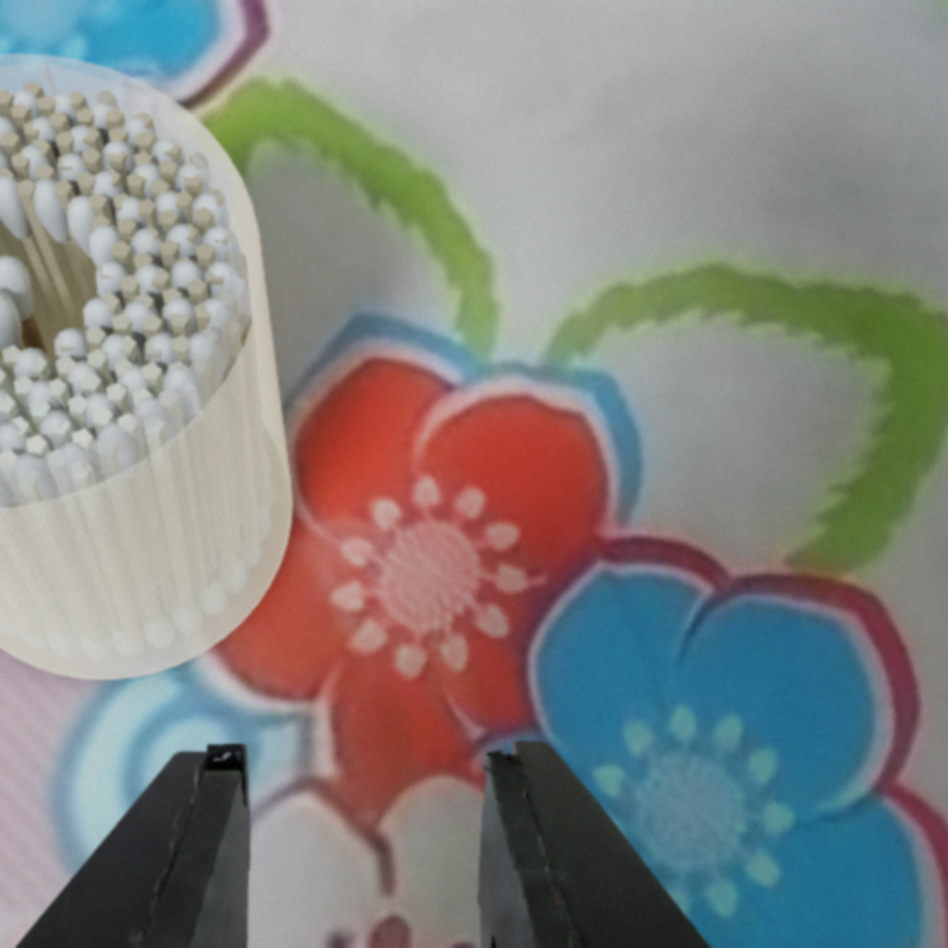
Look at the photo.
How much does the wrist need to advance for the fingertips to be even with point x=329, y=815 in cm? Return JSON.
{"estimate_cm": 6.0}
Please estimate how far point x=390, y=343 lies ahead of the gripper tips along its pointing axis. I need it in cm. Return JSON.
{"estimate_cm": 12.1}
Sideways, where's point x=329, y=815 compared to the fingertips in cm? Return JSON. Positive means left.
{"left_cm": 0.6}
Please tell me how far I should go up or down in the gripper's frame to center on point x=329, y=815. I need it in cm. Return JSON. Use signs: + is up.
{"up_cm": -6.3}
